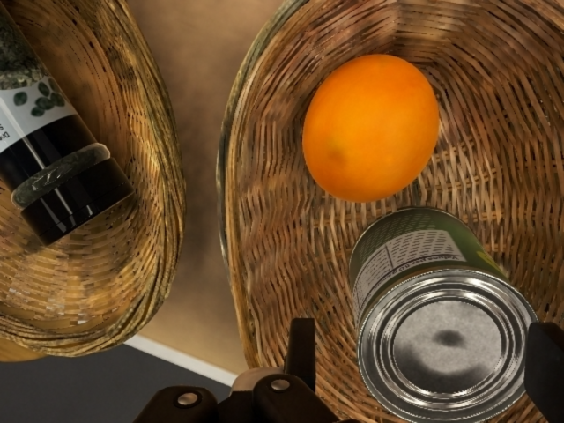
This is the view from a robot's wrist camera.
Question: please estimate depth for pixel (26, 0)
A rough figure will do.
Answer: Seen from the camera, pixel (26, 0) lies at a depth of 10 inches.

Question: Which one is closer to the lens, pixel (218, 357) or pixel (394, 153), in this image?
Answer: Looking at pixel (218, 357) and pixel (394, 153), what sits nearer the lens is pixel (394, 153).

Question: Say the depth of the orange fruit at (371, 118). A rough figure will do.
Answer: In camera coordinates, the orange fruit at (371, 118) has a depth of 8 inches.

